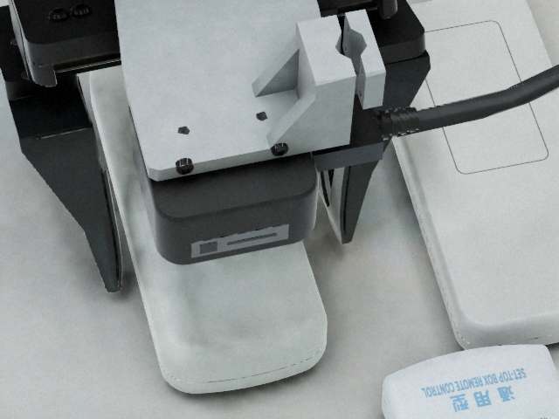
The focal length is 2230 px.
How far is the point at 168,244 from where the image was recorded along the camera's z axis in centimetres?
55.9

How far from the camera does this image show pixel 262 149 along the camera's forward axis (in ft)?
1.806

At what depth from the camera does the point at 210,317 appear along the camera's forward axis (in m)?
0.642

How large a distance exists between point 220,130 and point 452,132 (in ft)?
0.510

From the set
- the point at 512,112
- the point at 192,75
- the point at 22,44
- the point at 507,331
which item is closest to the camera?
the point at 192,75

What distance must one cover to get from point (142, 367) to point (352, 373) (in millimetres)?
62

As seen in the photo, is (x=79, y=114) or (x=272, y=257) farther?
(x=272, y=257)

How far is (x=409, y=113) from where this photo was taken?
1.873 ft

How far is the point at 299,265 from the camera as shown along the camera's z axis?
654 millimetres

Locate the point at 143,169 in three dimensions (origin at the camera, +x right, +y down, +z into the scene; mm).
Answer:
(-34, -10, 558)

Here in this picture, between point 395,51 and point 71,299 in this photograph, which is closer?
point 395,51

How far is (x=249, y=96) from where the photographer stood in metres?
0.559

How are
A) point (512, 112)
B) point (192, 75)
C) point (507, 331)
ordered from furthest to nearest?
point (512, 112) > point (507, 331) > point (192, 75)

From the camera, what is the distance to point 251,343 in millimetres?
637

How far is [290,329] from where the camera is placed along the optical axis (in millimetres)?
640

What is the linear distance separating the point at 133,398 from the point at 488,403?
0.344 ft

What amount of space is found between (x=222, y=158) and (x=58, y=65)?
2.90 inches

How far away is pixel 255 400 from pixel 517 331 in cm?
7.9

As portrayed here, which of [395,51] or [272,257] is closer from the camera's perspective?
[395,51]

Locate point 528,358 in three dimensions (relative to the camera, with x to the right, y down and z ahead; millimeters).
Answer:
(71, 42, 635)

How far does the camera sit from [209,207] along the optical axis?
1.803 ft

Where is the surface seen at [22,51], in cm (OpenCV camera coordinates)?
(-7.1, -4.4, 61.6)
